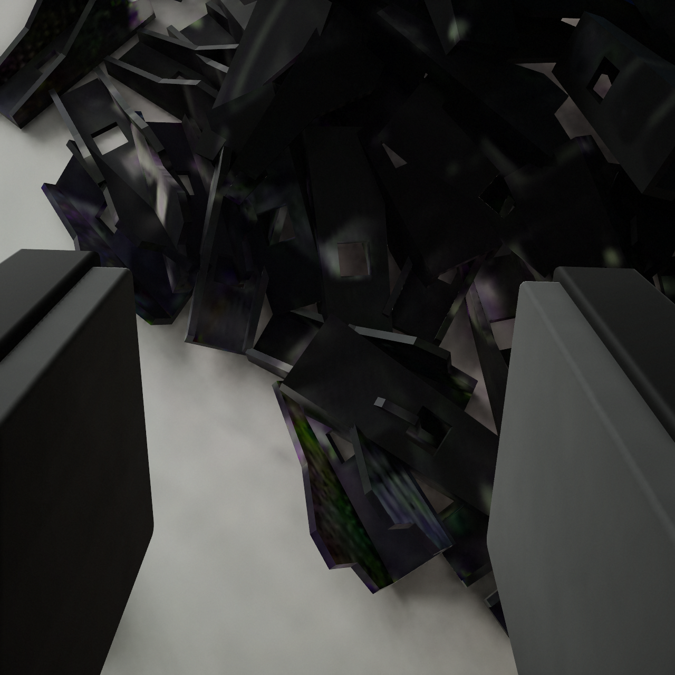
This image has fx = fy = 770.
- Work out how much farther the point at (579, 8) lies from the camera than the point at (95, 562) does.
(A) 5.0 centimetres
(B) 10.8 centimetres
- B
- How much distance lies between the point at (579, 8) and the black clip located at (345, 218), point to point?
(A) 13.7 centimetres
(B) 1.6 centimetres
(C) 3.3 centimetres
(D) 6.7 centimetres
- D
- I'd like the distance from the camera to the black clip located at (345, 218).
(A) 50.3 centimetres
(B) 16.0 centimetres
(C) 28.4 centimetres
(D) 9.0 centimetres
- B
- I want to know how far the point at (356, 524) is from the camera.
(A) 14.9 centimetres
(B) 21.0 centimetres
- A
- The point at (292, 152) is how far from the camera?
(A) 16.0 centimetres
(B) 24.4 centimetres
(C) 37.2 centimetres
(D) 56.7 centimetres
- A
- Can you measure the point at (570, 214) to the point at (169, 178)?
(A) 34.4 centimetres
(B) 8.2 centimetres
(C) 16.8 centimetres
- B
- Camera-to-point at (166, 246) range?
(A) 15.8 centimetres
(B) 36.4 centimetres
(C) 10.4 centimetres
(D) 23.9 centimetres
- A
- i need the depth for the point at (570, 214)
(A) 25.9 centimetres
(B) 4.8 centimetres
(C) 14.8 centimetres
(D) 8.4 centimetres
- C
